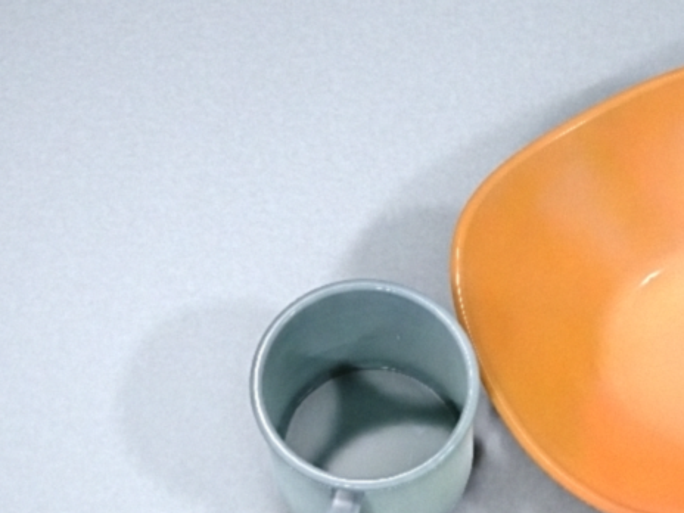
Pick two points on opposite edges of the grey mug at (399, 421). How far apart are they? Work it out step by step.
Physical size ≈ 8.9 cm
Edge pixels: (271, 464), (479, 395)
Apparent size = √((479 − 271)² + (464 − 395)²) = 219 px
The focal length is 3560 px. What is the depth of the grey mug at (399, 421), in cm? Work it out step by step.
Distance = focal length × physical size ÷ apparent size = 3560 × 8.9 ÷ 219 = 144.7 cm
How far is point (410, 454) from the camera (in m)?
1.442
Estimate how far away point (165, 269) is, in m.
1.477
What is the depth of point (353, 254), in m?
1.479
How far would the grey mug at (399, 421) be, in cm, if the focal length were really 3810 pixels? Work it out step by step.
Distance = focal length × physical size ÷ apparent size = 3810 × 8.9 ÷ 219 = 154.8 cm
